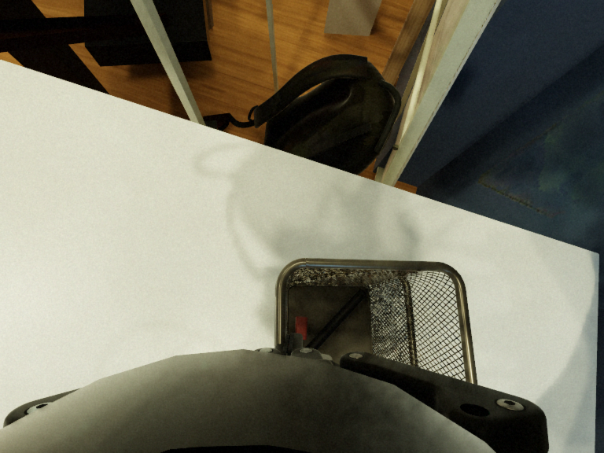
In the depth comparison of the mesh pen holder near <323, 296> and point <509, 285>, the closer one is the mesh pen holder near <323, 296>.
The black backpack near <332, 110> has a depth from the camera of 756 millimetres.
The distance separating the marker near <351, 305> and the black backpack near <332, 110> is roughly 635 millimetres.
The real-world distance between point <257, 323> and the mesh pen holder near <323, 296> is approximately 87 millimetres.
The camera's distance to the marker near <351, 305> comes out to 239 millimetres.
